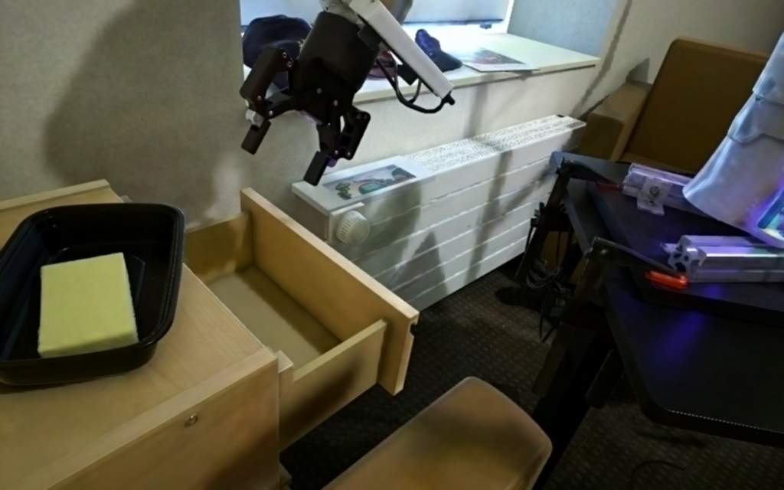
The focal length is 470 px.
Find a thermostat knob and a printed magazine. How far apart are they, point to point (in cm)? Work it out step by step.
Thermostat knob: pixel (351, 227), depth ≈ 87.7 cm
Printed magazine: pixel (491, 62), depth ≈ 130.6 cm
Offset across the image ≈ 59.0 cm
Depth offset = 130.6 − 87.7 = 42.9 cm
Distance = √(offset across the image² + depth offset²) = √(59.0² + 42.9²) = 72.9 cm
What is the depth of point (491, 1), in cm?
162.5
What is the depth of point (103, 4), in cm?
59.8
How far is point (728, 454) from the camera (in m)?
1.28
